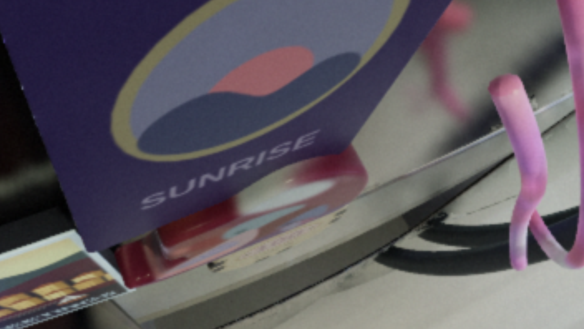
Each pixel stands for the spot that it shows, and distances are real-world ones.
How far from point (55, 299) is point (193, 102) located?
0.116 m

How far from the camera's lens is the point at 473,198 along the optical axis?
75.9 cm

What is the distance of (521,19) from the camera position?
14.3cm

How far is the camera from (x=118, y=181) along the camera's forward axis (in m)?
0.097

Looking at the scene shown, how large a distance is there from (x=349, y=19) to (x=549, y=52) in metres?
0.121

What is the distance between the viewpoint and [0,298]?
14.4cm

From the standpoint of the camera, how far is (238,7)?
68 millimetres

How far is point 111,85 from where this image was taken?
2.72 inches

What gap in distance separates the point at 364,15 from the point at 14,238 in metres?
0.084

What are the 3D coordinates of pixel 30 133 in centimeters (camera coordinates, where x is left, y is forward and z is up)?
(4.3, 8.8, 0.5)

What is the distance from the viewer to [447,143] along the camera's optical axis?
242 mm

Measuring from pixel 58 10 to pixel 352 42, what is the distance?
5.2cm

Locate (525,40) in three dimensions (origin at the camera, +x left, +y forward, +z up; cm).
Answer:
(-5.8, 16.1, 3.2)

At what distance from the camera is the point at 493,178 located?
67.2 cm

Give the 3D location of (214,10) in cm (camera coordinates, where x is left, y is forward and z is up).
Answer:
(0.9, 6.6, 1.8)

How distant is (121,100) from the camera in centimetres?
7.4
